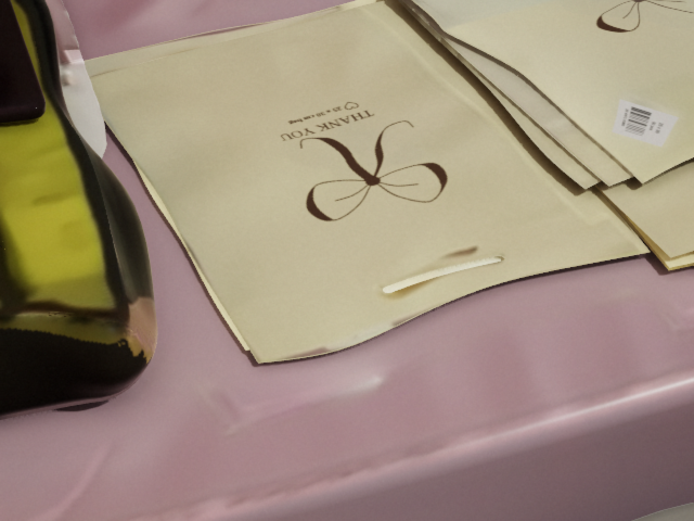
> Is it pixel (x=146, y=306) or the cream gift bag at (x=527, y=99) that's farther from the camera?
I'd go with the cream gift bag at (x=527, y=99).
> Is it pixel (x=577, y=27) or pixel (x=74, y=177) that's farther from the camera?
I'd go with pixel (x=577, y=27).
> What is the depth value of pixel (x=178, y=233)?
About 1.19 meters from the camera.
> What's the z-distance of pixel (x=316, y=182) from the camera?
1.22 meters from the camera.
